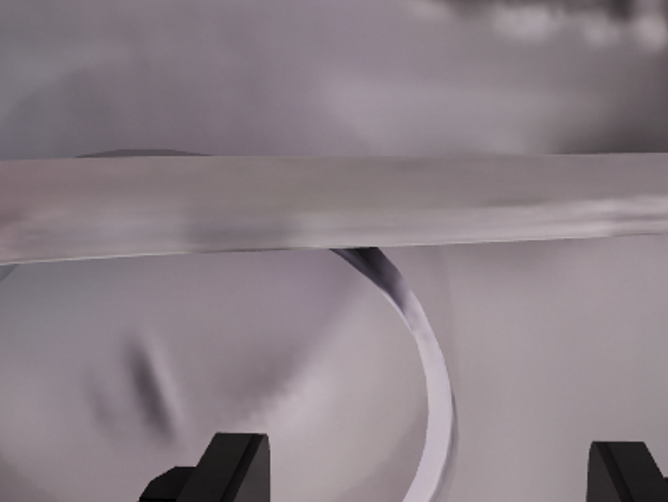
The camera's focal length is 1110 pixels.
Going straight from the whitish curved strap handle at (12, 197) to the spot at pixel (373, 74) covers 5.7 centimetres.
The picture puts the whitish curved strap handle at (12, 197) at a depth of 15.2 centimetres.
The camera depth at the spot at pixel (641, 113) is 16.9 centimetres.
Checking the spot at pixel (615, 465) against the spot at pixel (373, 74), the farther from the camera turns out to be the spot at pixel (373, 74).
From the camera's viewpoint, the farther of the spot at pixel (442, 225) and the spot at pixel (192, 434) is the spot at pixel (192, 434).
